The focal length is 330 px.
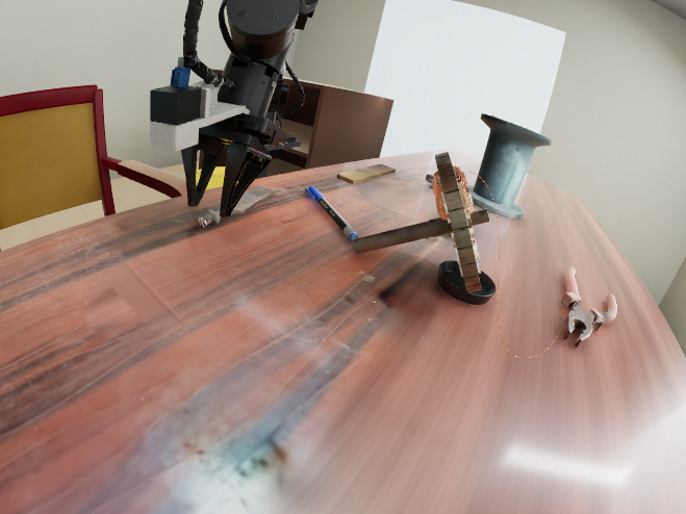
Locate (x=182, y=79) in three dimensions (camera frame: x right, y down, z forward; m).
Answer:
(-0.117, -0.128, 0.197)

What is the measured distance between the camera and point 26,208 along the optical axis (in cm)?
54.9

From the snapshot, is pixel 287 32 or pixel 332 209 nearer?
pixel 287 32

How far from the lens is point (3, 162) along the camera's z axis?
0.47 metres

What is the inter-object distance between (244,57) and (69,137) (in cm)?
71.8

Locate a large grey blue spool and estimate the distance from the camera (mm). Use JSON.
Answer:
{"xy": [500, 161], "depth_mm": 568}

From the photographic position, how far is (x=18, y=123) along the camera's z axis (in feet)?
1.54

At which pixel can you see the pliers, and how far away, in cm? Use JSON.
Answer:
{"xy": [573, 303], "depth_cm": 31.4}

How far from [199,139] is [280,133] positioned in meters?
0.08

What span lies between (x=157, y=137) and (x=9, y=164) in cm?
72.5

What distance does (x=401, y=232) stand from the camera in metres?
0.30

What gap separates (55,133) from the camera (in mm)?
569

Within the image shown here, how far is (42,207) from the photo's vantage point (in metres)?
0.59

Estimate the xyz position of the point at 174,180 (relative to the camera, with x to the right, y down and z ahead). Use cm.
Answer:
(-36.2, -16.2, 63.5)

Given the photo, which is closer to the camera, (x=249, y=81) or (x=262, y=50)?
(x=262, y=50)

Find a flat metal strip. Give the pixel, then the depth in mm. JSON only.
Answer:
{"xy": [348, 177], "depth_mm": 537}

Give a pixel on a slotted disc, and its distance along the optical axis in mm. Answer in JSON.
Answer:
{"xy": [460, 217], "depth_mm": 227}

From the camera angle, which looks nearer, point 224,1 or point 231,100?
point 224,1

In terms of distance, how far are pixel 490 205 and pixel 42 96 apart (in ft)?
3.47

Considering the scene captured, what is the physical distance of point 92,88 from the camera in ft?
1.99

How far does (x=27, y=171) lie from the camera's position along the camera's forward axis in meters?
0.53
